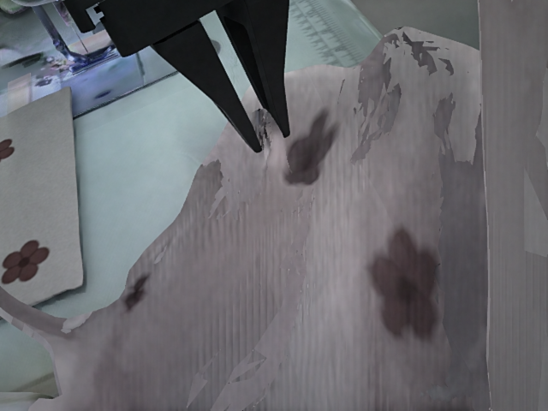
| the point at <212, 328> distance from viewpoint (inches) | 10.9 |
| the point at <310, 257> ↔ the sewing machine slide plate near <117, 69> distance (inches) | 11.2 |
| range to the sewing machine slide plate near <117, 69> (inches) | 19.2 |
